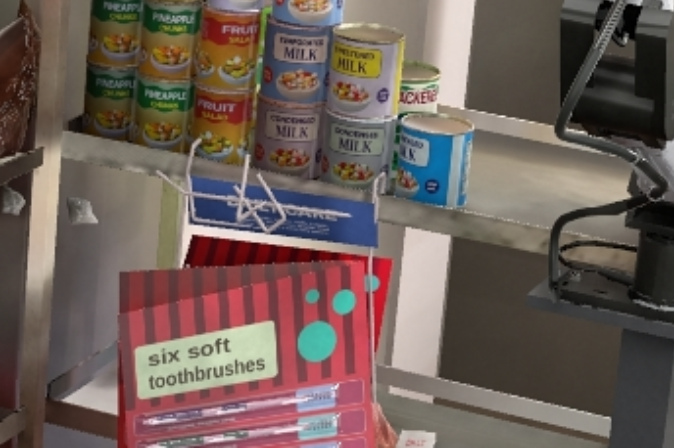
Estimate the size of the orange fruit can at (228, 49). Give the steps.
Actual span ≈ 8.0 cm
Endpoints: (225, 91), (232, 13)
Span in pixels = √((232 − 225)² + (91 − 13)²) = 78 px
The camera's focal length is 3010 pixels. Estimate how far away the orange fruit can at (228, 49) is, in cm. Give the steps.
Distance from the camera = focal length × actual span ÷ span in pixels = 3010 × 8.0 ÷ 78 = 308.7 cm
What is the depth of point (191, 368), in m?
2.878
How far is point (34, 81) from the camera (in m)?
3.101
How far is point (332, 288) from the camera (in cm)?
292.8
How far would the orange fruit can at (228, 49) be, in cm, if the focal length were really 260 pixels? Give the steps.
Distance from the camera = focal length × actual span ÷ span in pixels = 260 × 8.0 ÷ 78 = 26.7 cm
